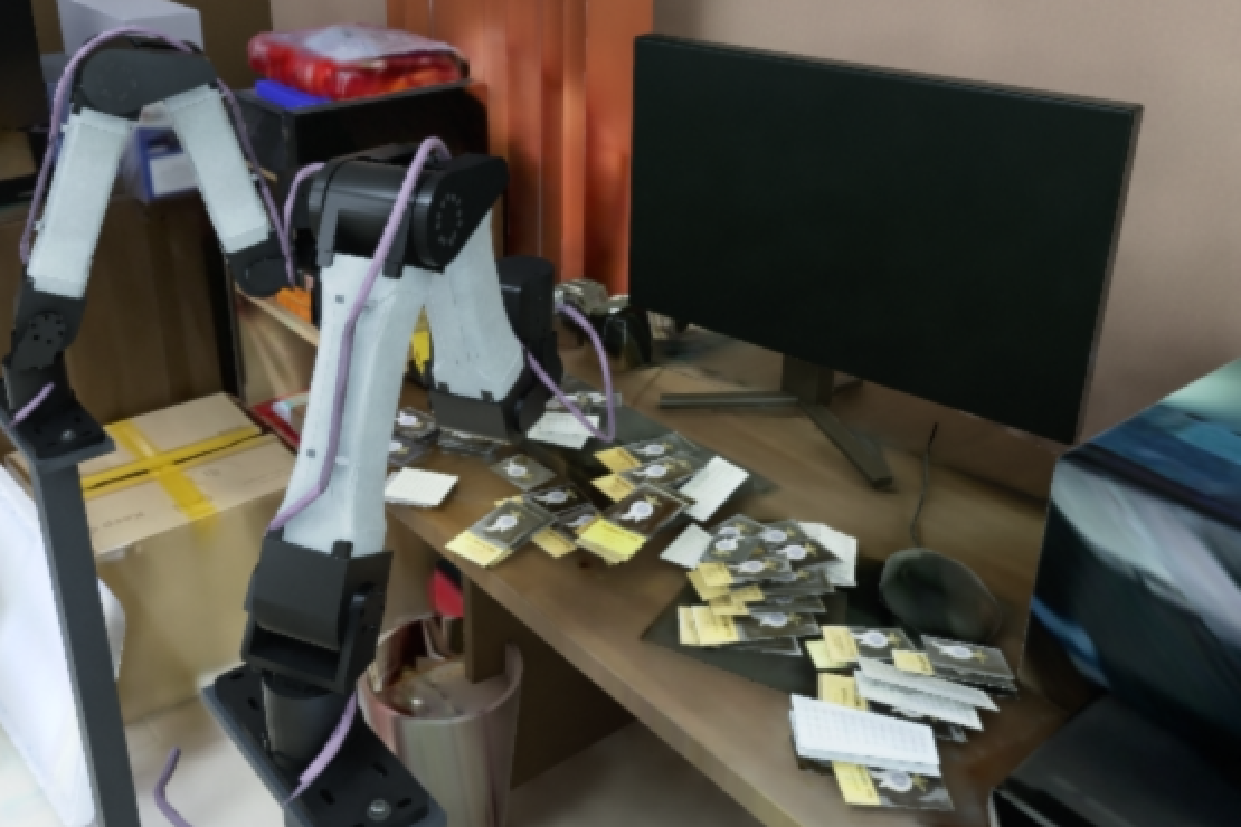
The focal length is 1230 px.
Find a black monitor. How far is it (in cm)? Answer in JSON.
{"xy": [841, 206], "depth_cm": 115.4}
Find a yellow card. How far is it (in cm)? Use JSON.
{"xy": [911, 662], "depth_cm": 91.4}
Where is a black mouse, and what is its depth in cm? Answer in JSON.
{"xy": [913, 586], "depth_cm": 98.4}
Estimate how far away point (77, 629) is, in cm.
139.6
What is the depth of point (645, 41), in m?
1.25
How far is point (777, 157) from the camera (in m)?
1.19
